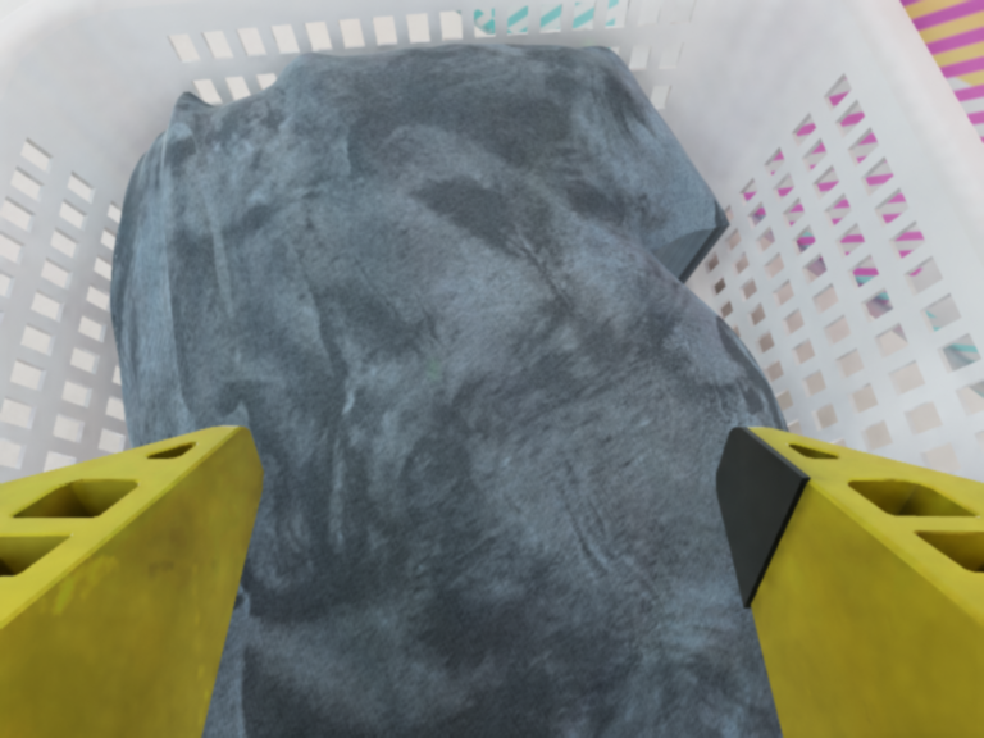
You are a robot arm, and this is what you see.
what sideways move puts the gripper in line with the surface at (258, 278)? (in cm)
About 6 centimetres left, I think.
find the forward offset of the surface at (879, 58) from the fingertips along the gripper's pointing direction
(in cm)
10 centimetres ahead.
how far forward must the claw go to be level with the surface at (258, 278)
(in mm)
57 millimetres along the approach axis.
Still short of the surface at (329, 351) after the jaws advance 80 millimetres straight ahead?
no
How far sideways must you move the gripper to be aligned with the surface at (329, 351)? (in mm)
Maybe 39 millimetres left.
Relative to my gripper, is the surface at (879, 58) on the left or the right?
Should be right.
